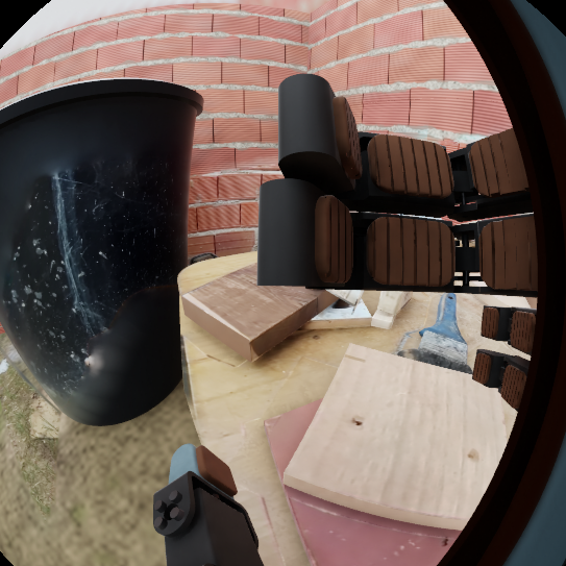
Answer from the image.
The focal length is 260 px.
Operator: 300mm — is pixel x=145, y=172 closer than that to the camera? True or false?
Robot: false
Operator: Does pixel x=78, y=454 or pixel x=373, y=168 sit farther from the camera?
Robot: pixel x=78, y=454
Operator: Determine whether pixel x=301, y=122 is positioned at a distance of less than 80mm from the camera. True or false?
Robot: true
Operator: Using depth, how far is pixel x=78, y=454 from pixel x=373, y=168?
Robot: 1320mm
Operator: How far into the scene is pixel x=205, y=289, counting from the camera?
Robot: 311mm
